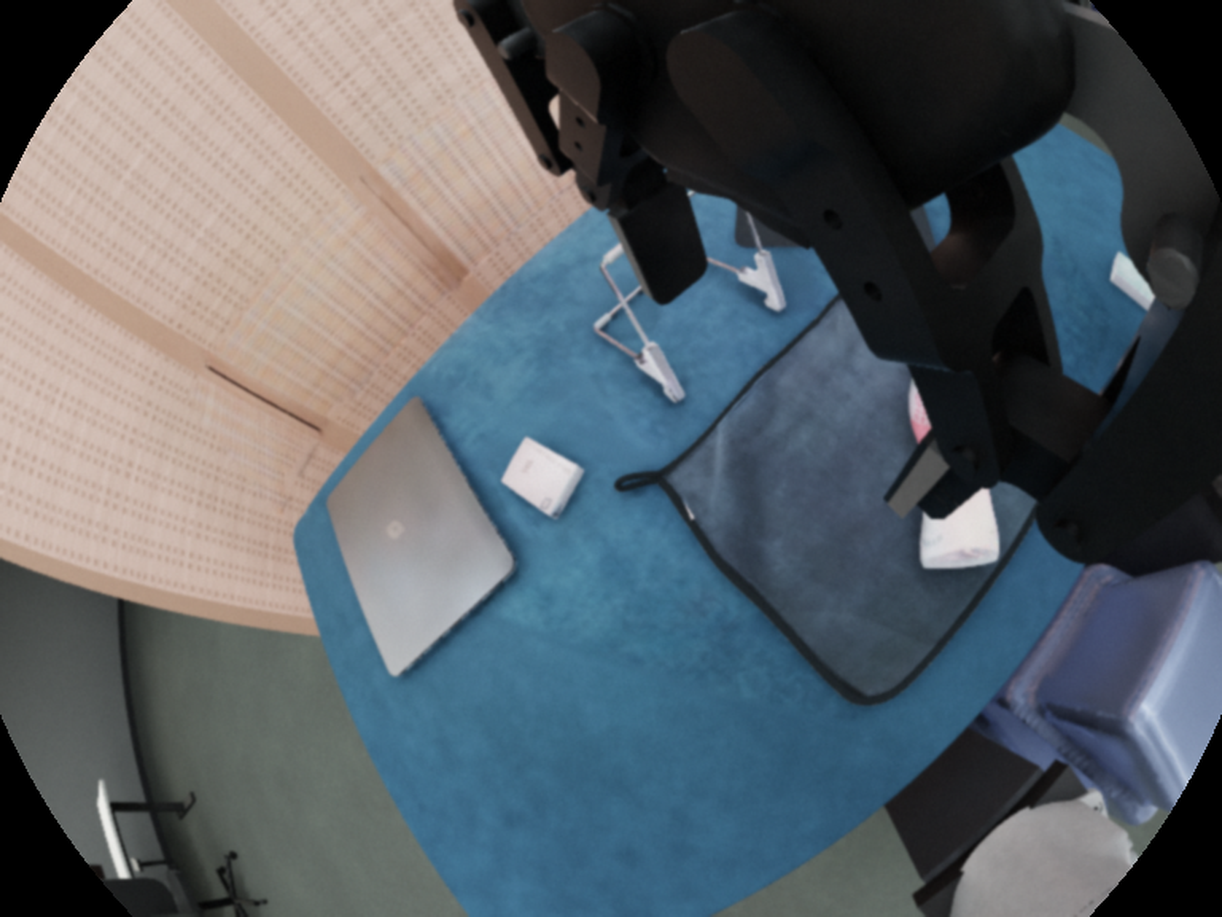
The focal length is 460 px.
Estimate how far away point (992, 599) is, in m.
0.273
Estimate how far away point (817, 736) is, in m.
0.293
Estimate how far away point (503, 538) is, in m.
0.451
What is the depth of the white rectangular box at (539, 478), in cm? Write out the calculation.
Actual span ≈ 5.4 cm
Edge pixels: (528, 500), (555, 452)
Span in the image = √((555 - 528)² + (500 - 452)²) = 55 px
Distance from the camera = focal length · actual span / span in the image = 460 · 5.4 / 55 = 45.2 cm
